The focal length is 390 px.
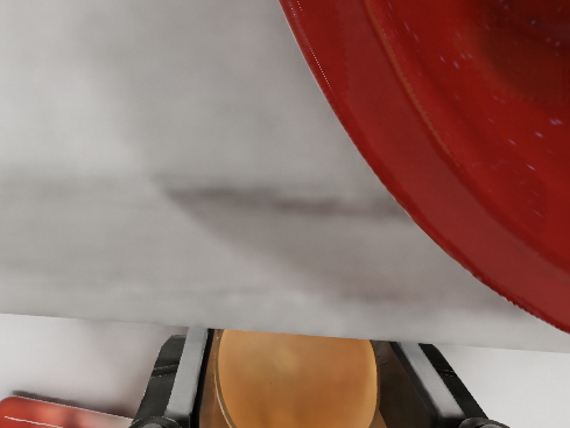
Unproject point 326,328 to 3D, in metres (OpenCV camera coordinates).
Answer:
(0.009, 0.025, 0.089)

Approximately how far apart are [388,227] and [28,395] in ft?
0.458

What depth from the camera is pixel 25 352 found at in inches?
5.02

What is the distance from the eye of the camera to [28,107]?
87 millimetres

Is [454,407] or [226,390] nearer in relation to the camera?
[454,407]

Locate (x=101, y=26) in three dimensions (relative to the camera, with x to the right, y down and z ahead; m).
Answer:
(-0.040, -0.041, 0.081)

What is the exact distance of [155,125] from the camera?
0.091 m

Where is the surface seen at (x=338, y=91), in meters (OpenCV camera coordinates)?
(0.005, -0.011, 0.036)

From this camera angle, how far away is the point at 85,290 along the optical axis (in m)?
0.081

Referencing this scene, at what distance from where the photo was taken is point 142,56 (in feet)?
0.276

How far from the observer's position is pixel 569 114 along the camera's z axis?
3.30 inches

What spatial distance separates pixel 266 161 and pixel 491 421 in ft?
0.229

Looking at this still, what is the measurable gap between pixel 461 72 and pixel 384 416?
0.270ft

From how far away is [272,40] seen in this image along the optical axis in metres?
0.085

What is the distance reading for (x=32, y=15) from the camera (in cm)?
7.9

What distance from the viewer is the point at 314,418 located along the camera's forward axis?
11.7 centimetres

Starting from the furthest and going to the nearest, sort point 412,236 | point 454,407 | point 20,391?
point 20,391, point 412,236, point 454,407

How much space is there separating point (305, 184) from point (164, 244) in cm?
3.8

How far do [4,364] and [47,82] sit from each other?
103 mm

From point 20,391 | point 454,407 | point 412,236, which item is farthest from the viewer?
point 20,391

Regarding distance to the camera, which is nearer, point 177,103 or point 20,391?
point 177,103
